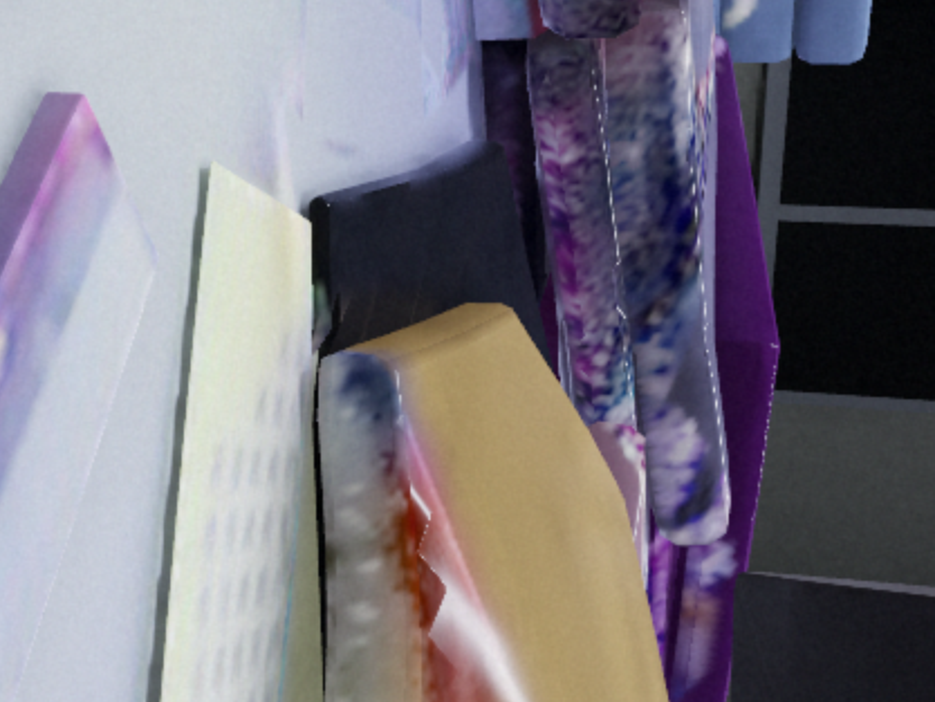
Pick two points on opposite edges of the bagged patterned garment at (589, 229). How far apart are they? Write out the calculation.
True size ≈ 3.6 cm
Opposite edges: (545, 234), (616, 227)
Size in the image = sqrt((616 - 545)^2 + (234 - 227)^2) = 71 px
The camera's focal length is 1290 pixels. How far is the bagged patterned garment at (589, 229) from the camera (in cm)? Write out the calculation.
Distance = focal length * true size / size in the image = 1290 * 3.6 / 71 = 65.4 cm
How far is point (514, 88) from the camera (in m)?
0.624
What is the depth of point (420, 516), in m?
0.325
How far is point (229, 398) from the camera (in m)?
0.281
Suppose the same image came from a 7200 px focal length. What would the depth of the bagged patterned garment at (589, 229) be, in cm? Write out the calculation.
Distance = focal length * true size / size in the image = 7200 * 3.6 / 71 = 365.1 cm
